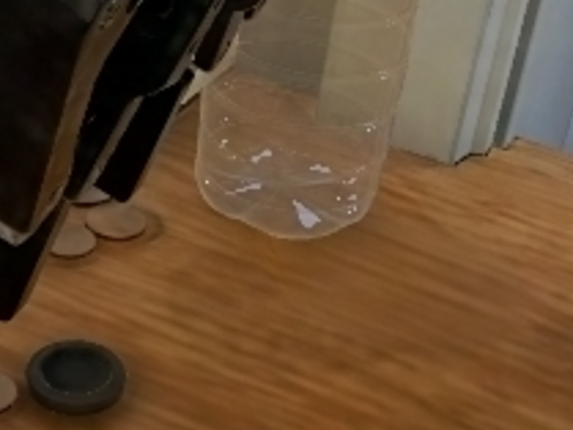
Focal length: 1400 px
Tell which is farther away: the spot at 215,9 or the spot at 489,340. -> the spot at 489,340
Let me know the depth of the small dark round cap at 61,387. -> approx. 372 mm
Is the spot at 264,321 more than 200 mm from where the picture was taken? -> yep
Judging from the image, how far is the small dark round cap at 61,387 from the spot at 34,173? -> approx. 168 mm
